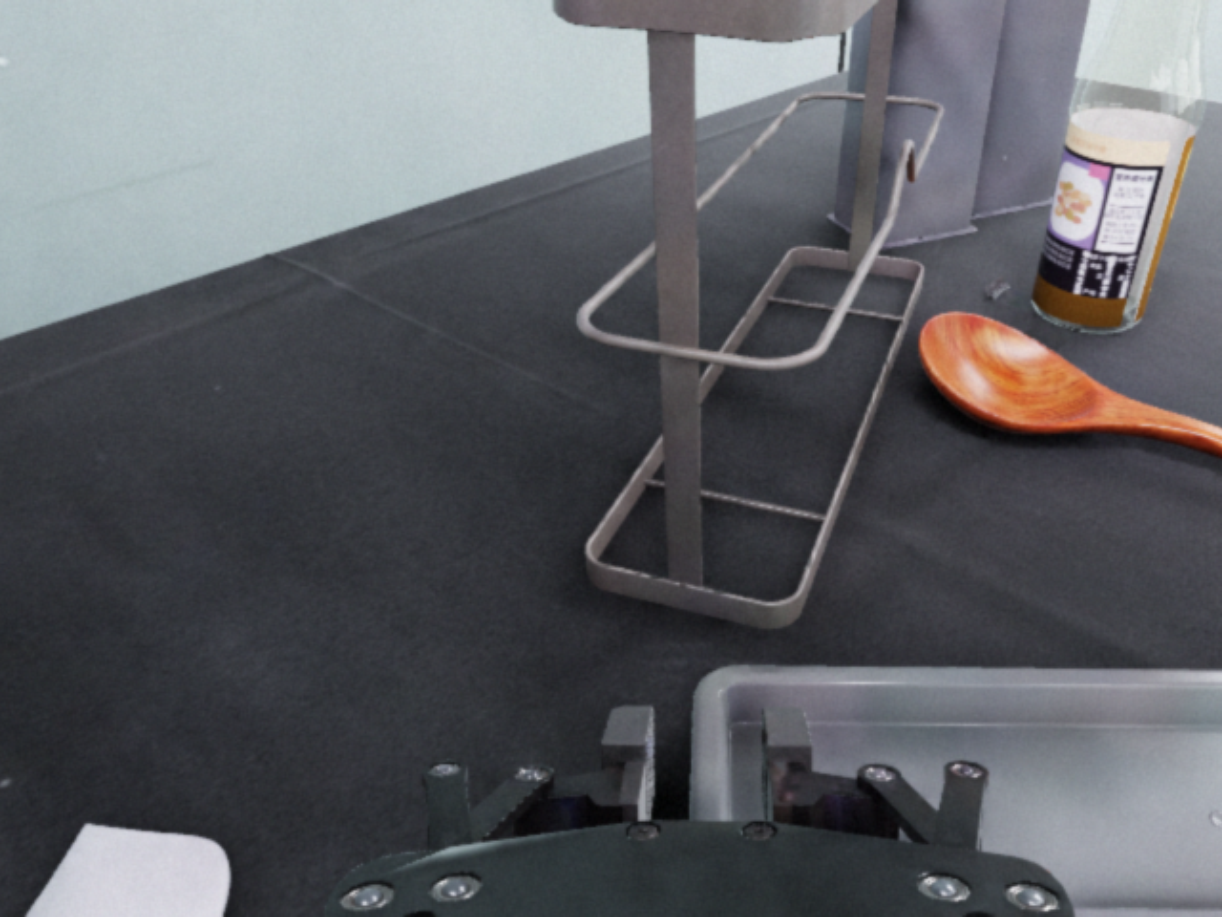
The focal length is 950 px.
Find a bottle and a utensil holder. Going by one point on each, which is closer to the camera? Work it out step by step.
Bottle: at (1123, 107), depth ~ 34.8 cm
Utensil holder: at (669, 195), depth ~ 19.9 cm
Compare the depths: 19.9 < 34.8
Answer: utensil holder
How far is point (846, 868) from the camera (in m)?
0.121
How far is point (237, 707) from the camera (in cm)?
23.5
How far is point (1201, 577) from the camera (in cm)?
27.5
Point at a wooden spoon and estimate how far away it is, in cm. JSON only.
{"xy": [1005, 360], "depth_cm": 36.3}
